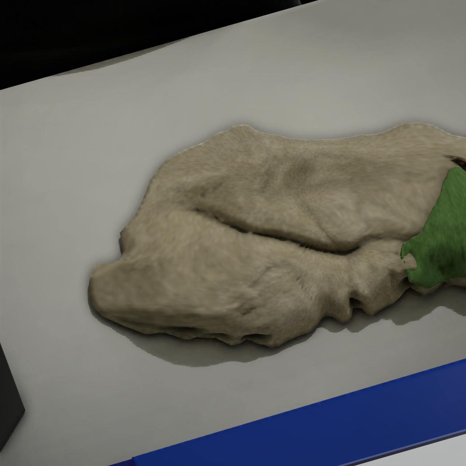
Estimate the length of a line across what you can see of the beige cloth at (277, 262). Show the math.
True size ≈ 10.6 cm
Edge pixels: (276, 134), (278, 346)
Size in pixels = sqrt((278 - 276)^2 + (346 - 134)^2) = 212 px
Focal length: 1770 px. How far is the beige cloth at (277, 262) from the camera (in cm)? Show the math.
Distance = focal length * true size / size in pixels = 1770 * 10.6 / 212 = 88.5 cm
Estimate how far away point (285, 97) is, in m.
0.894
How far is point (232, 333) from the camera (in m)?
0.817
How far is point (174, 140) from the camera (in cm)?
88.5
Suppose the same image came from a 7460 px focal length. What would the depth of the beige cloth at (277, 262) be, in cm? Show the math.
Distance = focal length * true size / size in pixels = 7460 * 10.6 / 212 = 373.0 cm
